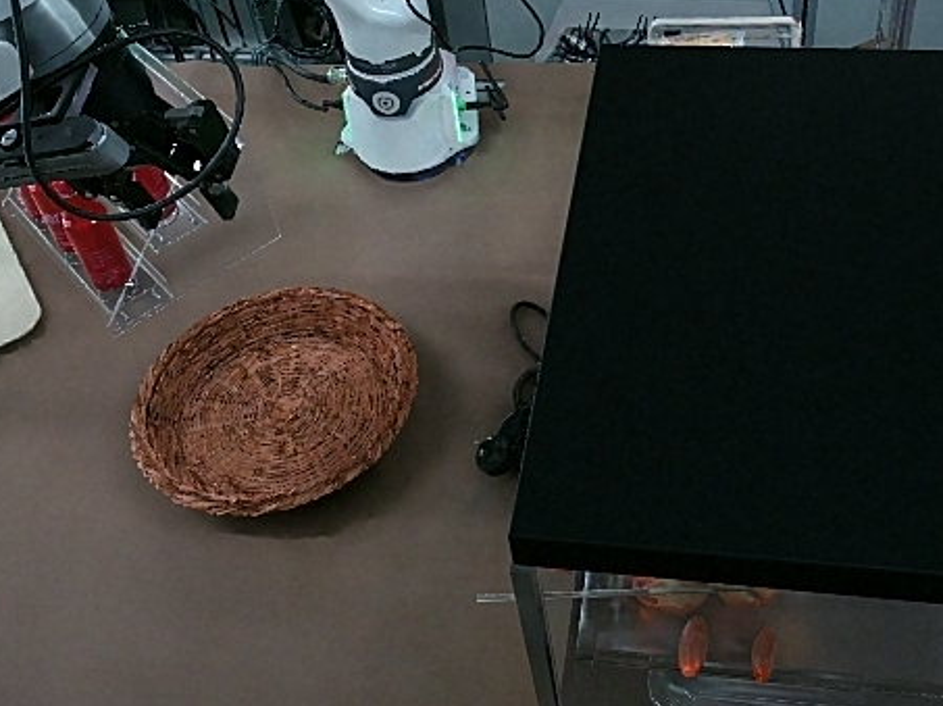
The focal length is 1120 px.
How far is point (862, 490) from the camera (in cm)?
61.3
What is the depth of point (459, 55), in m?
2.33
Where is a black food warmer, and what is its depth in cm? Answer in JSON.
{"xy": [856, 248], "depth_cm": 74.6}
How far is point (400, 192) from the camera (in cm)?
146.5
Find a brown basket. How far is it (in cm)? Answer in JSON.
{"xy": [242, 444], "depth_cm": 116.6}
